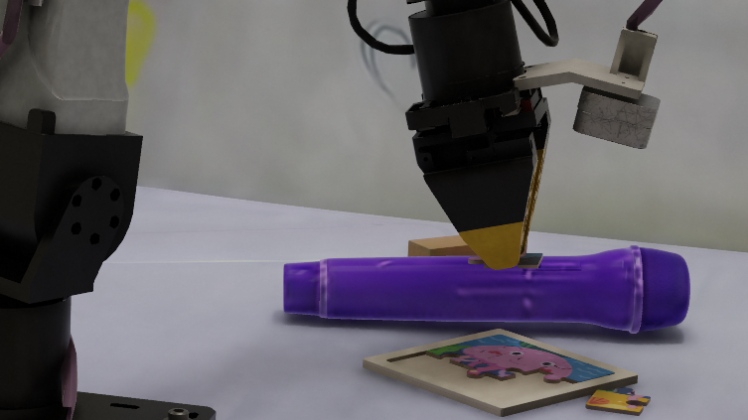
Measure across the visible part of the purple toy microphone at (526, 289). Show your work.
Actual span ≈ 23.5 cm
Endpoints: (283, 289), (690, 289)
Span in the image = 690 - 283 = 407 px
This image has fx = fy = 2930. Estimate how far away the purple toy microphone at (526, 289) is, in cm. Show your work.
Depth = focal length × actual span / span in the image = 2930 × 23.5 / 407 = 169.2 cm
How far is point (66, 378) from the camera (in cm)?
140.8
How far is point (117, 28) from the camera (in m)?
1.402
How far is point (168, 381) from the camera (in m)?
1.576
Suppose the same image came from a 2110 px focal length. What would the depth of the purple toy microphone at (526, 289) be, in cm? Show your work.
Depth = focal length × actual span / span in the image = 2110 × 23.5 / 407 = 121.8 cm
